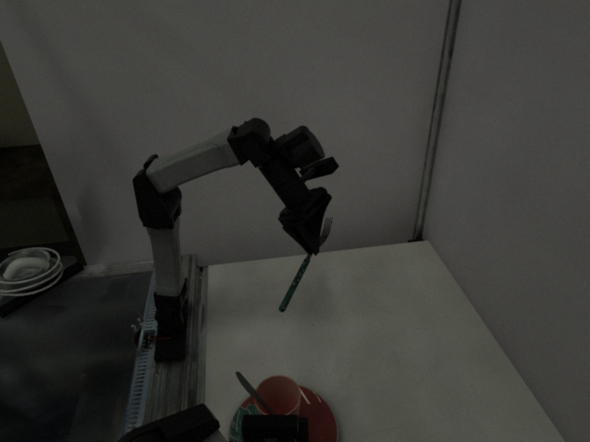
Prompt: What's nearer the camera in this picture, the coiled cable at (9, 291) or pixel (526, 405)? Answer in a sentence.
Response: Pixel (526, 405) is nearer.

Prompt: What distance is the grey table knife at (243, 381) from the camera at? Answer in a sentence.
Response: The depth is 0.765 m.

Prompt: Is the camera closer to pixel (351, 251) than to the fork at (293, 284)?
Response: Nope

Prompt: Compute the depth of pixel (447, 294) in camera coordinates. Answer in a sentence.
Response: I'd say 1.201 m.

Prompt: Which is at less depth: pixel (214, 152) or pixel (197, 354)? Answer in a sentence.
Response: That would be pixel (214, 152).

Prompt: Can you tell if pixel (454, 324) is more than 2 m away from the camera?
Response: Nope

Prompt: Pixel (197, 437) is how far from the camera? Answer in a sentence.
Response: Its depth is about 0.516 m.

